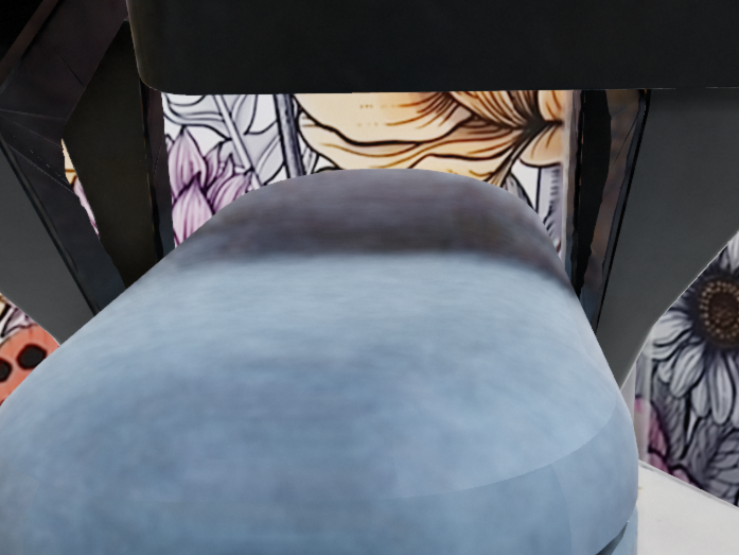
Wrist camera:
From the lens, pixel column 240, row 422 is about 3.8 in away.
Depth-wise, of pixel column 18, row 291 and pixel column 221, row 11, the nearer is pixel column 221, row 11.
Given pixel column 583, row 435 and pixel column 541, row 191, the farther one from the lens is pixel column 541, row 191.
Pixel column 159, row 516 sits 3.7 in from the camera.
As the crow flies, pixel column 240, row 422 to pixel column 583, row 435 is 1.1 in.
Looking through the camera, pixel column 351, row 175 is about 8.7 in away.
